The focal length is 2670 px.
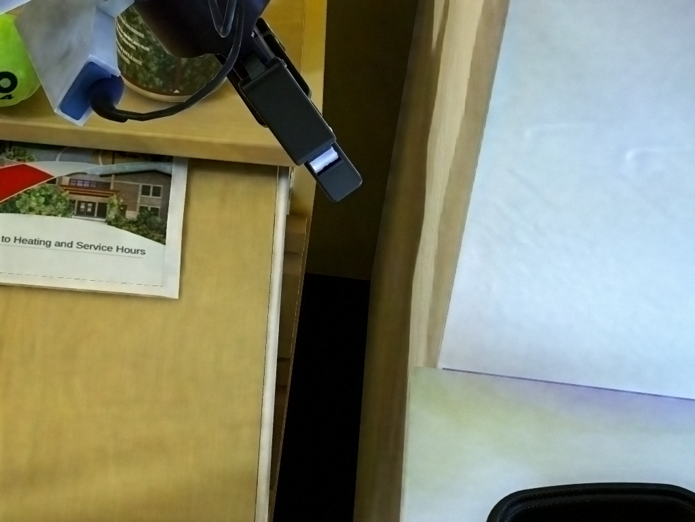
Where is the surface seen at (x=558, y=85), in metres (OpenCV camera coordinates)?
(0.123, -0.102, 1.562)

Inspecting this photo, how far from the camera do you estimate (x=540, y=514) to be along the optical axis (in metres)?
1.594

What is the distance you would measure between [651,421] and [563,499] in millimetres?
136

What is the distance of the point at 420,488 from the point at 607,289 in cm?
17.1

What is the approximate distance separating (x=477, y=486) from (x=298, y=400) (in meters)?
1.128

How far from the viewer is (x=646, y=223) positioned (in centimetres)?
162.9

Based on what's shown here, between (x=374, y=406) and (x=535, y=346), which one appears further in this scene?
(x=374, y=406)

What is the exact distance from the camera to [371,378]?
8.156 feet

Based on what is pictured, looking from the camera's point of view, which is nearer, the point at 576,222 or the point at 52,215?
the point at 576,222

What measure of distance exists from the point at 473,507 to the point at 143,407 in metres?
0.262

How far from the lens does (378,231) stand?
8.853 feet

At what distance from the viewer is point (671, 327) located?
1687 mm

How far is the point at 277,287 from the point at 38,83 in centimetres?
22.8

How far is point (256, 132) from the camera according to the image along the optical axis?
1940 millimetres

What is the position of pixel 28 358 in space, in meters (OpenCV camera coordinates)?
(-0.215, 0.066, 1.800)

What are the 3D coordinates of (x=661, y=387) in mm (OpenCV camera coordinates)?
(203, 82, 1723)

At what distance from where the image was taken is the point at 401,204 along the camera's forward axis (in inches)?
92.74

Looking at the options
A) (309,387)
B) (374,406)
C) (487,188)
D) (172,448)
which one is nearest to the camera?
(487,188)

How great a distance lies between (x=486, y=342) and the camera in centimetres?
170.4

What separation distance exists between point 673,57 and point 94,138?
0.537m

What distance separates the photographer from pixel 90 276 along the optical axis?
1.857 metres

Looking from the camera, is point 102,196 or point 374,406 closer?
point 102,196

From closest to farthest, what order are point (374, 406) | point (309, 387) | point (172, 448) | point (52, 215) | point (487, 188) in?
1. point (487, 188)
2. point (172, 448)
3. point (52, 215)
4. point (374, 406)
5. point (309, 387)
